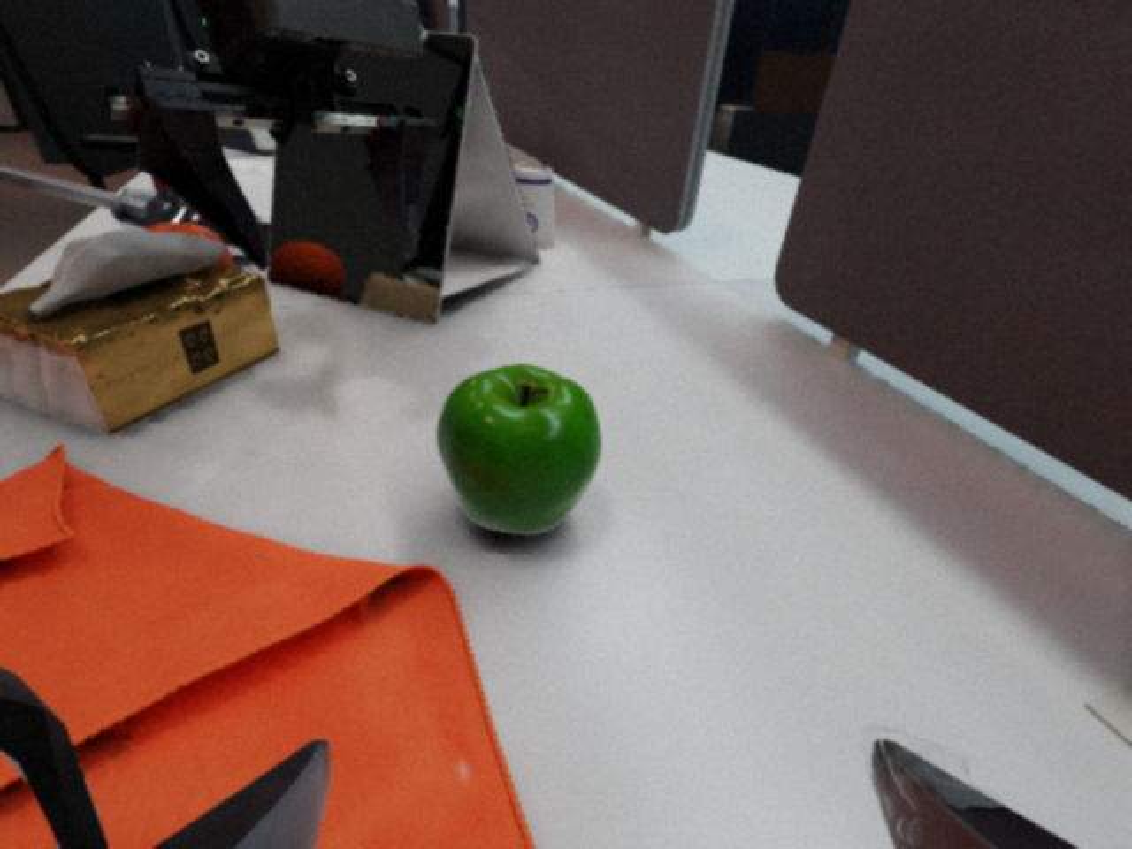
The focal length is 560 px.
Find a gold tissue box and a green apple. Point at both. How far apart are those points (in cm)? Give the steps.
Gold tissue box: at (94, 351), depth ~ 30.7 cm
Green apple: at (492, 446), depth ~ 24.2 cm
Offset in the image plane ~ 23.1 cm
Depth offset = 30.7 - 24.2 = 6.5 cm
Straight-line distance = sqrt(offset in the image plane**2 + depth offset**2) = sqrt(23.1**2 + 6.5**2) = 24.0 cm
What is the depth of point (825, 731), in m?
0.214
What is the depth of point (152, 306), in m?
0.340
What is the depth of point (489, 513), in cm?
26.1
